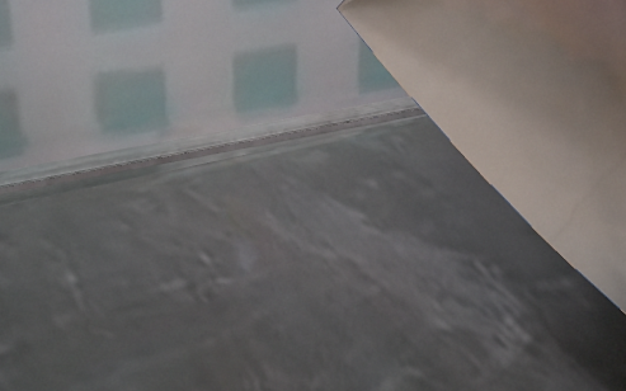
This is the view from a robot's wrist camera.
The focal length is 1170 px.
### Check whether the point at (182, 72) lies at a greater depth than the point at (381, 281). Yes or no?
Yes

### How long would a straight line from the point at (523, 123) to the point at (338, 20) be, in meters? Number only.
0.271

### Along the viewing direction, how far away is the point at (566, 361), in meters? Number only.
0.309

### which is nearer, the point at (151, 384) or the point at (523, 123)
point at (523, 123)

### How far does the point at (338, 20) lie from the point of view of this shot, in meters? Number only.
0.508

### So how far away from us is the point at (306, 262) in this picture, in meters? Number only.
0.348

### Q: distance between the point at (566, 361) and the point at (381, 281), in meters? Number only.
0.059

